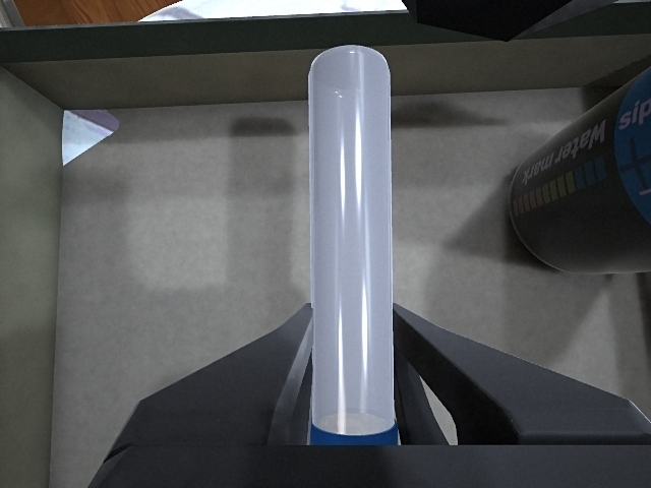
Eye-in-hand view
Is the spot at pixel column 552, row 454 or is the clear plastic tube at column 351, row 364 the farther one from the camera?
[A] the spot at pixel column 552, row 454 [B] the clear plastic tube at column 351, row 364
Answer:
B
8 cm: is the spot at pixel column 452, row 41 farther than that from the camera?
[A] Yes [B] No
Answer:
A
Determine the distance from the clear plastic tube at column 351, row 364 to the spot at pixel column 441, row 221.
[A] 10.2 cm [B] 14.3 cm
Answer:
A
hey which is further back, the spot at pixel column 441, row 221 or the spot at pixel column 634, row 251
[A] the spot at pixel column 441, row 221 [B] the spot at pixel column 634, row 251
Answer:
A
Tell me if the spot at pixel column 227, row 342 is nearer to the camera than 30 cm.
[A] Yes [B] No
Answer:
A
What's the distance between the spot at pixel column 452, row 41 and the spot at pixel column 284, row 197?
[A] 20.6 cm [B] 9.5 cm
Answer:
B
